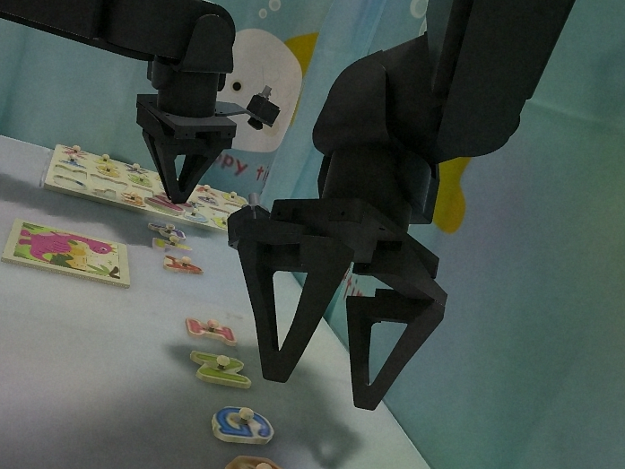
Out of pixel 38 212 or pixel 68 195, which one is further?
pixel 68 195

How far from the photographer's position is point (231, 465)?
410 mm

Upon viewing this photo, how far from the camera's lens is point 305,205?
1.247 feet

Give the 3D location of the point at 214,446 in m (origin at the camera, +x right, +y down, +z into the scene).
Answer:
(-0.061, 0.134, 0.432)

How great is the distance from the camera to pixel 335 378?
58.9 centimetres

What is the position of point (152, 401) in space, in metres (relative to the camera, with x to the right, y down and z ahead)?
(-0.106, 0.111, 0.456)

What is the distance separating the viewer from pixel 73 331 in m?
0.508

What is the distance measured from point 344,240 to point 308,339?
0.091 meters

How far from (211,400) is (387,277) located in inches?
6.74

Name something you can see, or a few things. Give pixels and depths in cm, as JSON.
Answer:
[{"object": "dinosaur puzzle board", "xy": [125, 274], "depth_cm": 63.1}]

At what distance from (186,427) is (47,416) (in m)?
0.084

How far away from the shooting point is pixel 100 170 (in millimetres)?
938

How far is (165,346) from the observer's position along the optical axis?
21.10 inches

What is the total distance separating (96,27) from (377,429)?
422 mm

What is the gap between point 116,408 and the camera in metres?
0.434

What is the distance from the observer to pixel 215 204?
99.5cm

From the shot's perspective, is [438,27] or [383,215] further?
[383,215]

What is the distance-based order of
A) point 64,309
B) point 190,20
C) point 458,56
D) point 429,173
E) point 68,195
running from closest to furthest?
point 458,56 → point 429,173 → point 64,309 → point 190,20 → point 68,195
